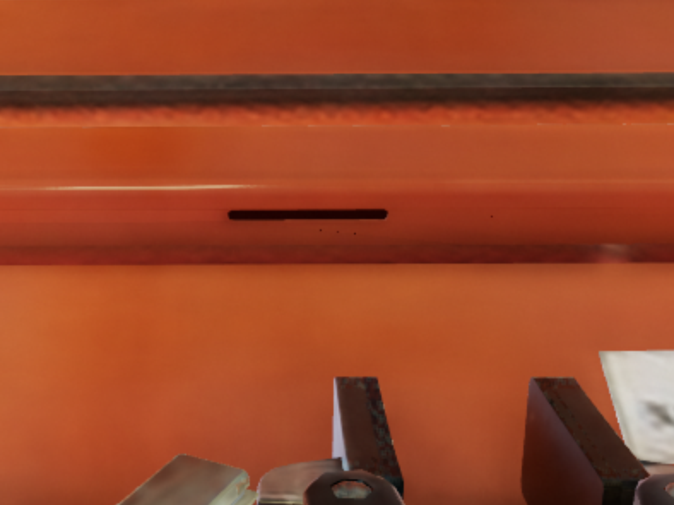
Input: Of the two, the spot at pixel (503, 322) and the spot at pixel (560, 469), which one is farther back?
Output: the spot at pixel (503, 322)
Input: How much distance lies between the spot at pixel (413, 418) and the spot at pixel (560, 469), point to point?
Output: 0.051 m
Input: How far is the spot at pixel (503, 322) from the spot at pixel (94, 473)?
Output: 0.089 m
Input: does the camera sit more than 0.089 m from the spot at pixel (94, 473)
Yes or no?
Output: yes
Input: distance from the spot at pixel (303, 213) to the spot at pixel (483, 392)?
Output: 0.053 m
